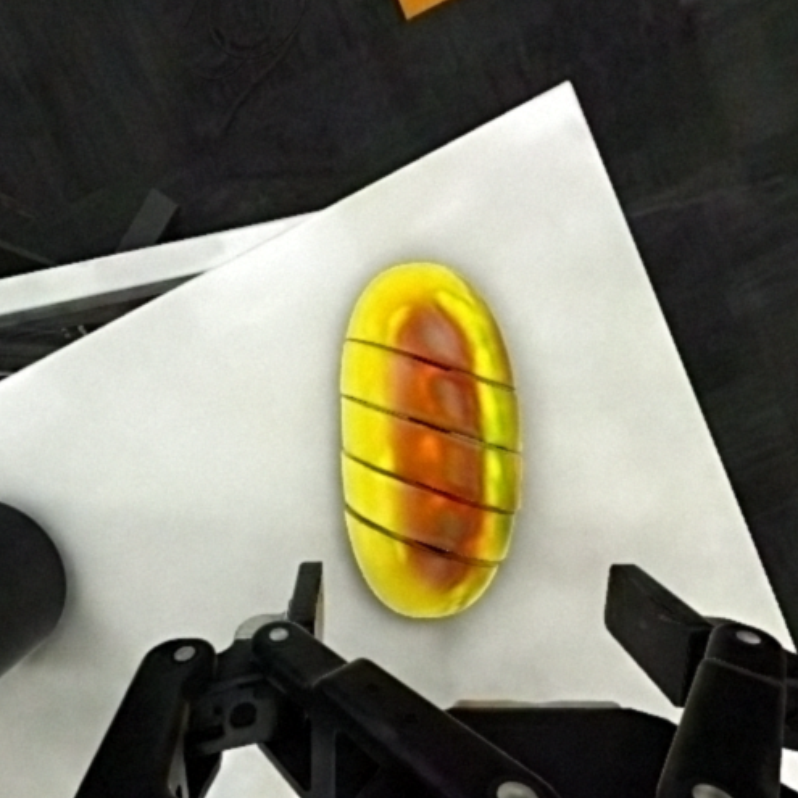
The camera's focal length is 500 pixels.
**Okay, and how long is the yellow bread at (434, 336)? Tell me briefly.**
I'd say 15.0 cm.

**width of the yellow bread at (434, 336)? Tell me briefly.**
Approximately 7.3 cm.

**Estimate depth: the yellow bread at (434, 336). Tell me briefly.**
Around 19.4 cm.

